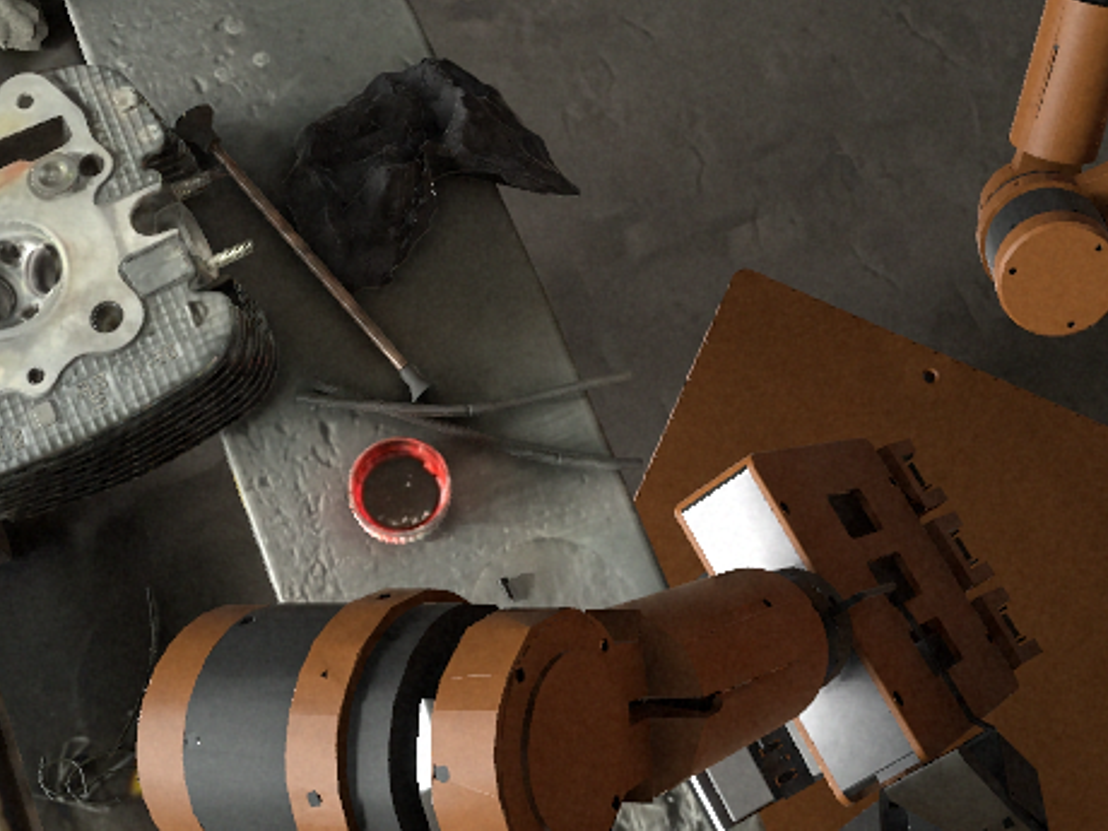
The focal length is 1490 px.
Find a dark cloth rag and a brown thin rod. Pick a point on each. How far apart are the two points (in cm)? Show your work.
Dark cloth rag: pixel (444, 119), depth ≈ 77.5 cm
Brown thin rod: pixel (186, 128), depth ≈ 75.0 cm
Gap in the image plane ≈ 12.6 cm
Depth gap = 77.5 - 75.0 = 2.5 cm
Straight-line distance = √(gap in the image plane² + depth gap²) = √(12.6² + 2.5²) = 12.8 cm
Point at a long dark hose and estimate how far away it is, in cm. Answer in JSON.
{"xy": [374, 408], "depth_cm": 72.2}
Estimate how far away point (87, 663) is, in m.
1.24
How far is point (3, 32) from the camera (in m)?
1.41
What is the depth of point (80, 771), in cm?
120.8
